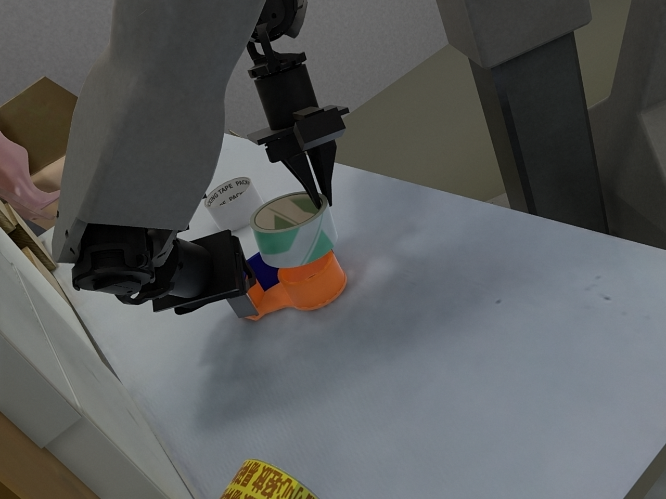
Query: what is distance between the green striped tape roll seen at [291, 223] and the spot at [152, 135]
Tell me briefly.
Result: Looks like 29.9 centimeters.
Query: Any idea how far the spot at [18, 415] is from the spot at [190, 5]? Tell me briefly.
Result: My estimate is 27.3 centimeters.
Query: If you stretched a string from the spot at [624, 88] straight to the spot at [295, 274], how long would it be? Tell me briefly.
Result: It's about 61.9 centimeters.
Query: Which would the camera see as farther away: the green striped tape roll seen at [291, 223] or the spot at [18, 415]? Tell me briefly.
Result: The more distant is the green striped tape roll seen at [291, 223].
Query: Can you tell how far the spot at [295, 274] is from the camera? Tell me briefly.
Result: 72.1 centimeters, roughly.
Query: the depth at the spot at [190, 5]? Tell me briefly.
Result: Roughly 39.1 centimeters from the viewpoint.
